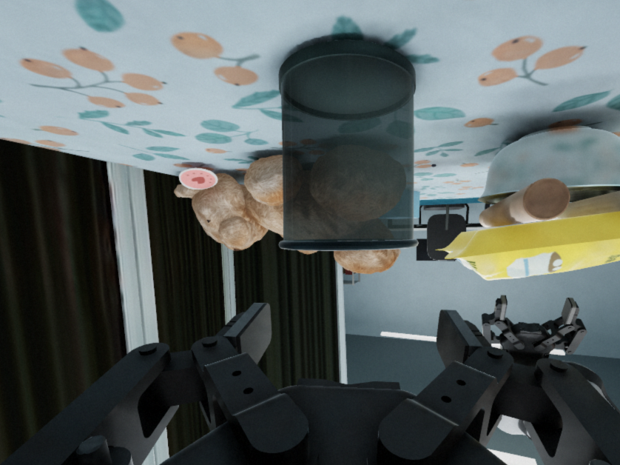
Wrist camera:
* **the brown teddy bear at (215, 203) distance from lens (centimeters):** 42.3
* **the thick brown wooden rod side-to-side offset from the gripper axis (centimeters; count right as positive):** 12.3
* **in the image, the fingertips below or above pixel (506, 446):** above
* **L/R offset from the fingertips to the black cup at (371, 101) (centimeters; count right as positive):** 0.8
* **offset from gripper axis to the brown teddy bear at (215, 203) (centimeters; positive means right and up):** -20.7, 4.1
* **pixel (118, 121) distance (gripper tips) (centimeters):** 26.4
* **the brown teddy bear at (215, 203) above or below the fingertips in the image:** above
